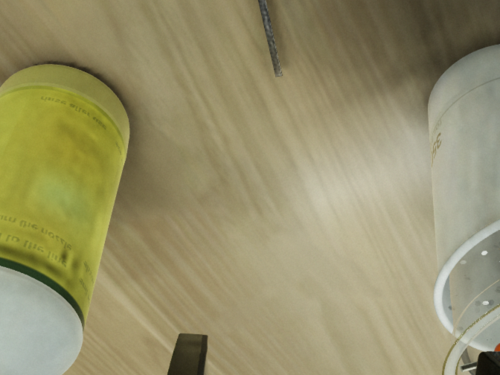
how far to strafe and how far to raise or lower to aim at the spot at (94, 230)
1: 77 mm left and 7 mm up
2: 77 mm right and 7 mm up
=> 1: 77 mm left and 7 mm up
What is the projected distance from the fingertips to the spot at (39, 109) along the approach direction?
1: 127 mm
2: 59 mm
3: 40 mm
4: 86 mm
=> 1: 127 mm
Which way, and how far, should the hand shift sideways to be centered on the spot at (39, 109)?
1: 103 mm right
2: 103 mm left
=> 2: 103 mm left
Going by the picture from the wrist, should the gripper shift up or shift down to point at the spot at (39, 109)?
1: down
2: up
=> 2: up
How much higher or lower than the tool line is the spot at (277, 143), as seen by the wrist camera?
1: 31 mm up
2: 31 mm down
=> 1: 31 mm up
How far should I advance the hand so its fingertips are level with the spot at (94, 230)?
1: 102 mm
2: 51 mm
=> 1: 102 mm
